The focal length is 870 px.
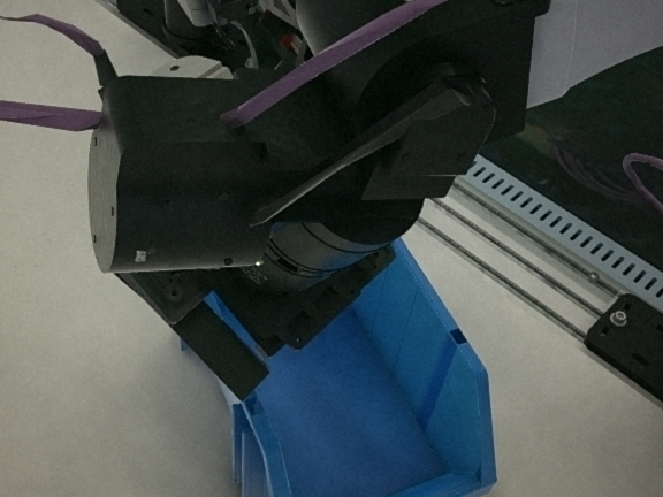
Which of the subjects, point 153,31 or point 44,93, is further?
point 153,31

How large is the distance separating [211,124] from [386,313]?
36.4cm

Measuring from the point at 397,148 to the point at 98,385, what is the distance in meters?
0.428

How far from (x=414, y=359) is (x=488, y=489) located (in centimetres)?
10.1

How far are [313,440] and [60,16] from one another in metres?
0.572

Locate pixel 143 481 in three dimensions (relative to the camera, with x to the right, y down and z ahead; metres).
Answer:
(-0.130, 0.161, 0.595)

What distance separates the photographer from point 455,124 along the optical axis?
0.929ft

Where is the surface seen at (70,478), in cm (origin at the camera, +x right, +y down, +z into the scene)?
(-17.9, 15.8, 59.2)

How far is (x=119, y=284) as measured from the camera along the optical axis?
0.703 metres

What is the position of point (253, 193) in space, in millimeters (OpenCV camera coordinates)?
(-28, -20, 317)

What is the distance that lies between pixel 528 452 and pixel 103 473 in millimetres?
304

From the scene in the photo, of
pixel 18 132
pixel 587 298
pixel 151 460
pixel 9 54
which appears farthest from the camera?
pixel 9 54

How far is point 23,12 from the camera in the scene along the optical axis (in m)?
0.934

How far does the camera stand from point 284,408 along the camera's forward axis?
636 millimetres

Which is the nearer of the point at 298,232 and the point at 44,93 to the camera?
the point at 298,232

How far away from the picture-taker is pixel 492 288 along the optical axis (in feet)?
2.400

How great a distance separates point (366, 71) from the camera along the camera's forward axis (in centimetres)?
27.8

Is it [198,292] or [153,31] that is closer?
[198,292]

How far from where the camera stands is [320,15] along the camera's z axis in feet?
0.999

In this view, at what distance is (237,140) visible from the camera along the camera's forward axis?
29.8 cm

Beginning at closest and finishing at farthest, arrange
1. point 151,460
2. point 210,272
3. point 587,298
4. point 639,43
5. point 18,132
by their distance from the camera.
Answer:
1. point 639,43
2. point 210,272
3. point 151,460
4. point 587,298
5. point 18,132

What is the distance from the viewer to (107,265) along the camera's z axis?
31.5 centimetres

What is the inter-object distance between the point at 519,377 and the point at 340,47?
46.7 centimetres
